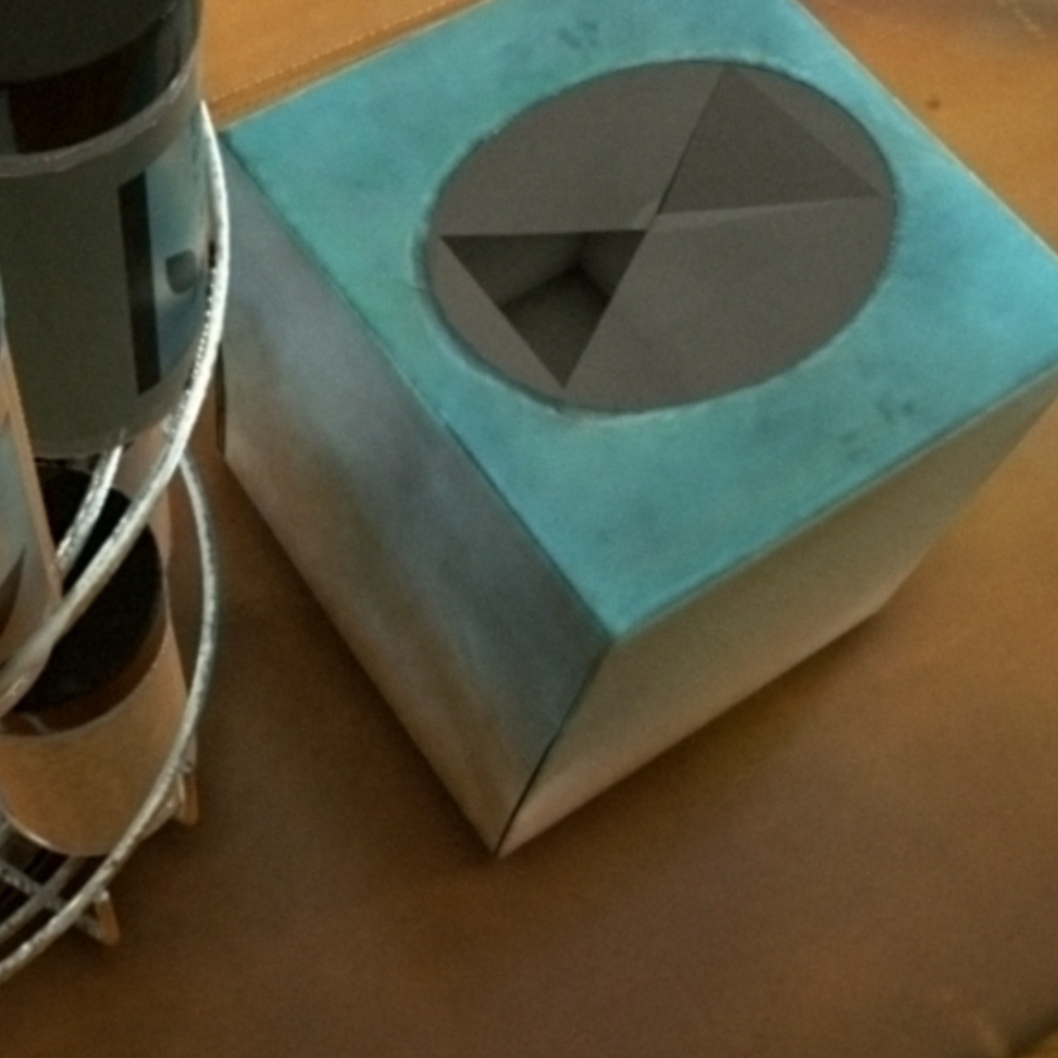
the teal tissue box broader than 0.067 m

yes

